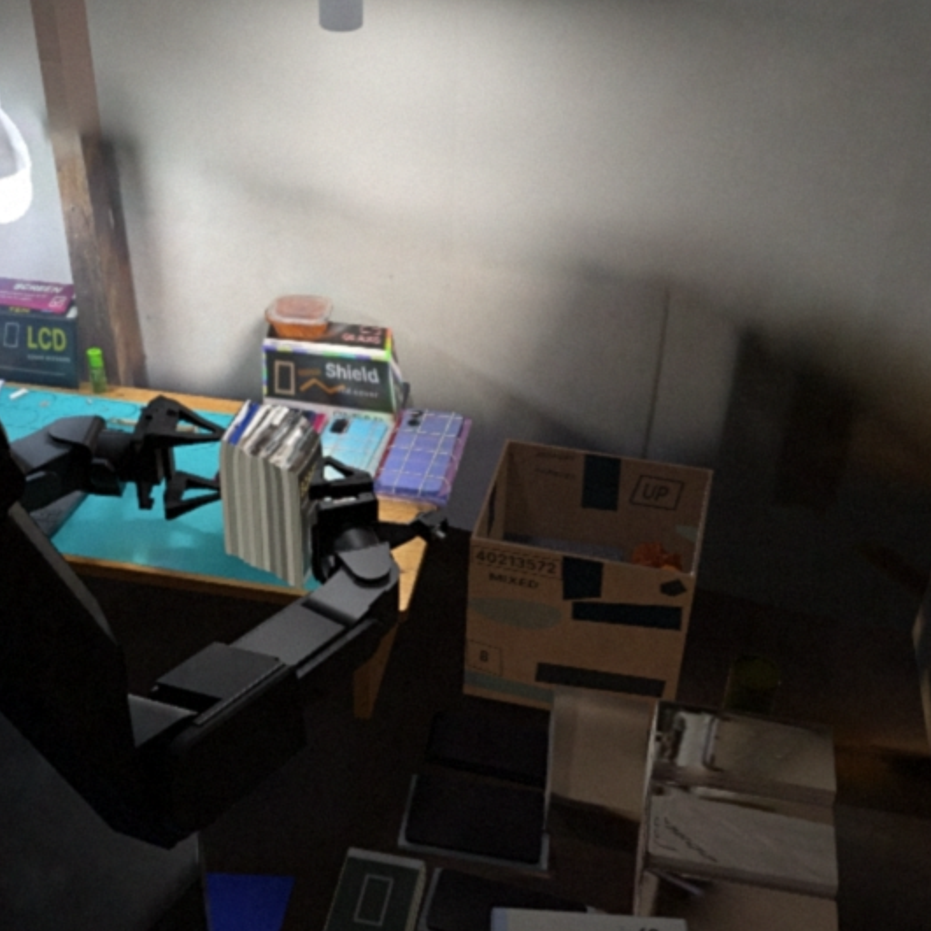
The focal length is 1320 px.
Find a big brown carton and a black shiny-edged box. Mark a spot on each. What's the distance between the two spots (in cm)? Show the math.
Big brown carton: at (525, 604), depth ~ 156.3 cm
Black shiny-edged box: at (367, 363), depth ~ 167.8 cm
Gap across the image ~ 34.6 cm
Depth gap = 167.8 - 156.3 = 11.5 cm
Straight-line distance = sqrt(gap across the image**2 + depth gap**2) = sqrt(34.6**2 + 11.5**2) = 36.5 cm
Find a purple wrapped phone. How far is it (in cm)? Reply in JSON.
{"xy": [433, 442], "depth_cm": 165.7}
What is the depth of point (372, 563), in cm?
128.5
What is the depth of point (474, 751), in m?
1.576
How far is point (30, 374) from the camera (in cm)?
177.1
